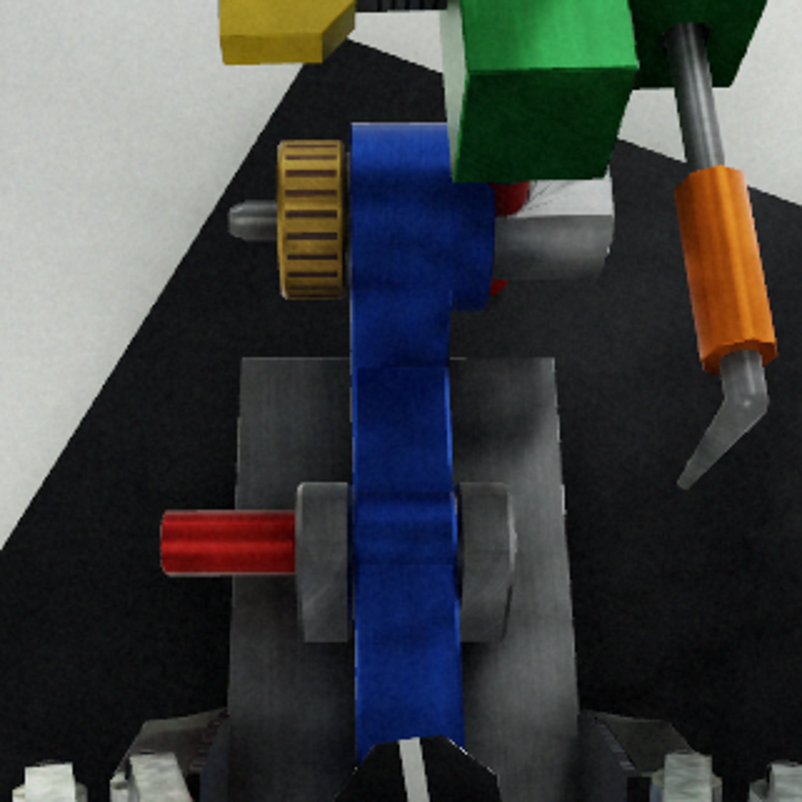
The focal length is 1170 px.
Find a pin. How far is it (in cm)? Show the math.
Location: (261, 555)
Opposite edges: (160, 542), (294, 542)
Apparent size = 294 - 160 = 134 px
Physical size: about 2.4 cm
Distance from the camera = focal length * physical size / apparent size = 1170 * 2.4 / 134 = 21.0 cm
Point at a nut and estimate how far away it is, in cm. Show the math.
Location: (311, 163)
Opposite edges: (312, 140), (312, 299)
Apparent size = 299 - 140 = 159 px
Physical size: about 2.8 cm
Distance from the camera = focal length * physical size / apparent size = 1170 * 2.8 / 159 = 20.6 cm
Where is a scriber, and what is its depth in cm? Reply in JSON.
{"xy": [725, 328], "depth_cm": 14.3}
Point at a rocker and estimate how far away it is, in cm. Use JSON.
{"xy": [410, 535], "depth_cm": 20.4}
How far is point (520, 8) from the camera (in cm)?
15.1
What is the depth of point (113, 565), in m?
0.255
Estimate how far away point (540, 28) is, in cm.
15.0
